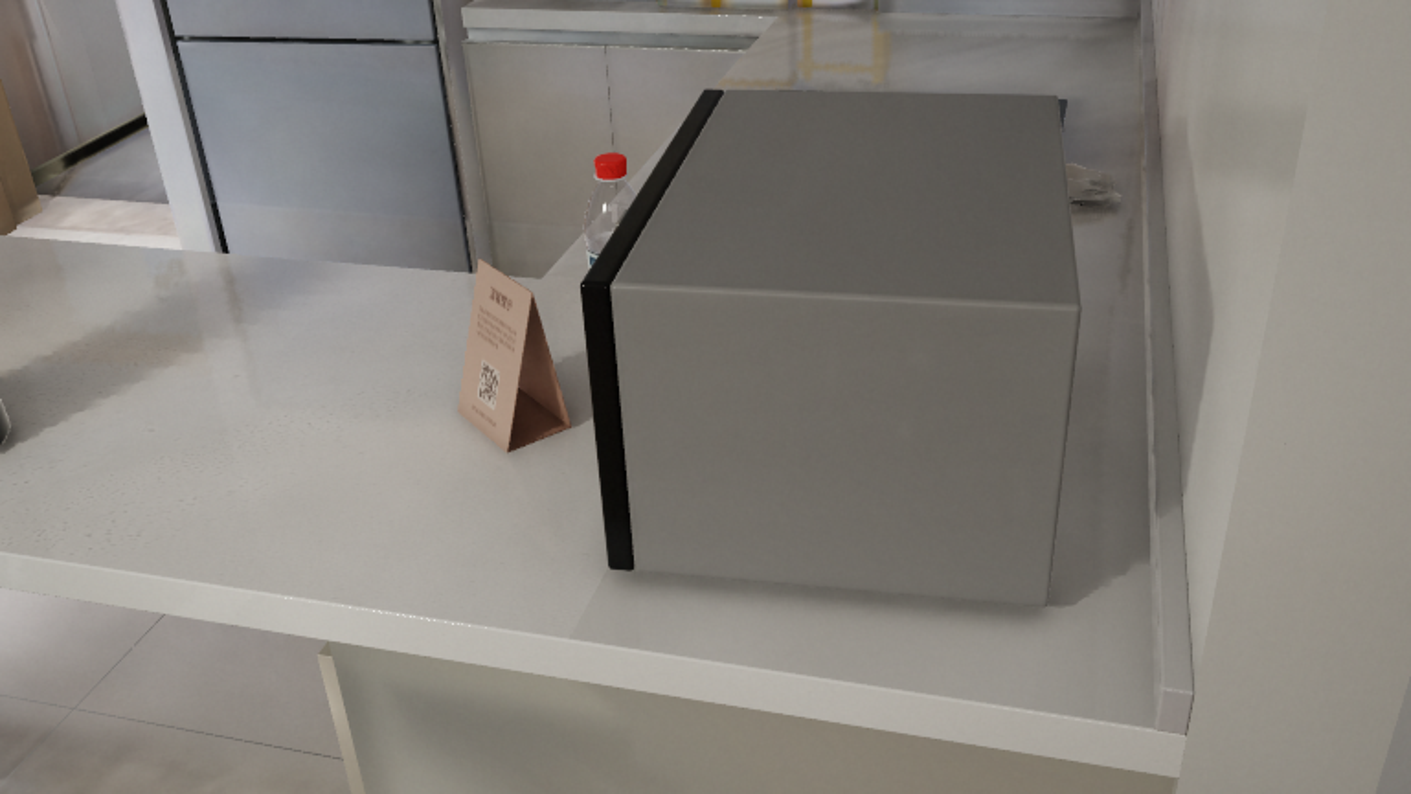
* **the microwave span across:** 13 inches
* **the sign span:** 6 inches
* **camera depth of the sign:** 47 inches
* **the microwave z distance from camera:** 36 inches
